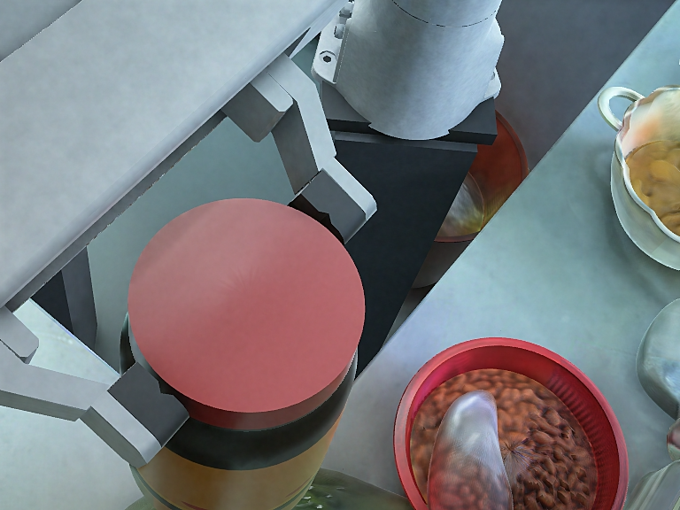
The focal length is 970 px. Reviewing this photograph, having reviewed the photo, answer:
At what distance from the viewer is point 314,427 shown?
24.8 centimetres

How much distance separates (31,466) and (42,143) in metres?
0.58

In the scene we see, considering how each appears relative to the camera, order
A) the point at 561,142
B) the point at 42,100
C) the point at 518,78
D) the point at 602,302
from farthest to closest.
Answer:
1. the point at 518,78
2. the point at 561,142
3. the point at 602,302
4. the point at 42,100

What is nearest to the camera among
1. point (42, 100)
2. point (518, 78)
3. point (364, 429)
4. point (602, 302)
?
point (42, 100)

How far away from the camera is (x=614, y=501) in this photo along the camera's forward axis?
0.73 m

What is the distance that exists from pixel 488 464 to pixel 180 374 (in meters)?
0.52

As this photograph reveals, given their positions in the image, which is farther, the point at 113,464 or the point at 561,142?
the point at 561,142

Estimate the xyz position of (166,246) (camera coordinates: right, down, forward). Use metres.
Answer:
(-0.042, -0.002, 0.237)

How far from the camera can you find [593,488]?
0.76 m

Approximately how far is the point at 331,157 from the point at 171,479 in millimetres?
100

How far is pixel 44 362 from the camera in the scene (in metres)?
0.77

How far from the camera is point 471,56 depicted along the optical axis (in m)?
0.86

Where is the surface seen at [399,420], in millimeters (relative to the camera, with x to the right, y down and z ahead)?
(45, 125, 737)

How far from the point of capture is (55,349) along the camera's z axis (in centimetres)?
78.1

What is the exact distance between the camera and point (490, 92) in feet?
3.14

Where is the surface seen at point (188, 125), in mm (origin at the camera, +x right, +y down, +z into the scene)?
(-36, -31, 231)

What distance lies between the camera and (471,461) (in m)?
0.70

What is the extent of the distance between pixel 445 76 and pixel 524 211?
0.495 ft

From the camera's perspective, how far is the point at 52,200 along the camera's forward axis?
0.693 ft

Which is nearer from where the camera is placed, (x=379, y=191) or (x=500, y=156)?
(x=379, y=191)

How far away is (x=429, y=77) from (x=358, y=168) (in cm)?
14.1

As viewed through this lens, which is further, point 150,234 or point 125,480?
point 150,234

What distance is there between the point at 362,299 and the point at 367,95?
27.02 inches
